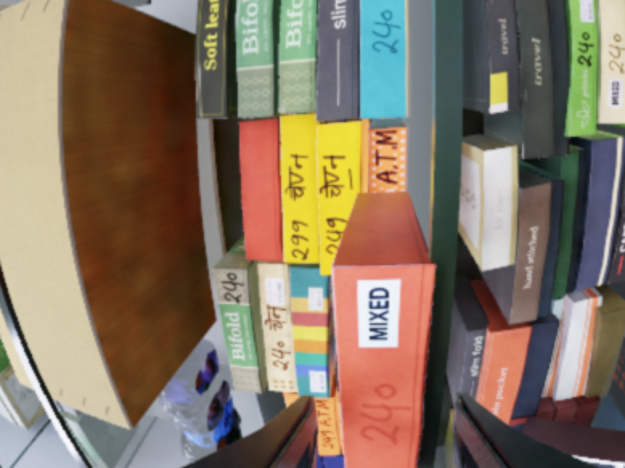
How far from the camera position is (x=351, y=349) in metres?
0.122

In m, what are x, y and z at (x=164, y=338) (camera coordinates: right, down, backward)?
(-0.134, 0.096, -0.320)

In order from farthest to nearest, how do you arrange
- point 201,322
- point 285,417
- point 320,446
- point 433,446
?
point 201,322 > point 320,446 > point 433,446 > point 285,417

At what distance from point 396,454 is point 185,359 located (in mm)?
274

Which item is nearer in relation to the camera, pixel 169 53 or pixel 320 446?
pixel 169 53

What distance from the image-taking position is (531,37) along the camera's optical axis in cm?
19.6

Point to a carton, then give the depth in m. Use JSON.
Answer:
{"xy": [167, 275], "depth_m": 0.329}

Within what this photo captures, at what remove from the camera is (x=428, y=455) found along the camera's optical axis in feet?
0.464

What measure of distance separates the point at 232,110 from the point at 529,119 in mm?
207

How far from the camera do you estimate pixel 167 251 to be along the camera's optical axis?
329 mm

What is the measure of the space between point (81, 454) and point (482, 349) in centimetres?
31.3

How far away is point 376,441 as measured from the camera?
0.432ft

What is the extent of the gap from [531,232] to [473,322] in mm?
101

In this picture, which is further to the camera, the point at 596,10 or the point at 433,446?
the point at 596,10

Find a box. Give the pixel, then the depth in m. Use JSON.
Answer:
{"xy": [378, 261], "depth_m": 0.116}

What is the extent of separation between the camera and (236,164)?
0.405 meters

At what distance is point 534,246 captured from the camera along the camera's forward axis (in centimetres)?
24.3

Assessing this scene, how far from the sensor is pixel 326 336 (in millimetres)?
290

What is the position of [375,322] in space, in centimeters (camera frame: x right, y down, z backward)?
(1.9, 2.8, -11.8)
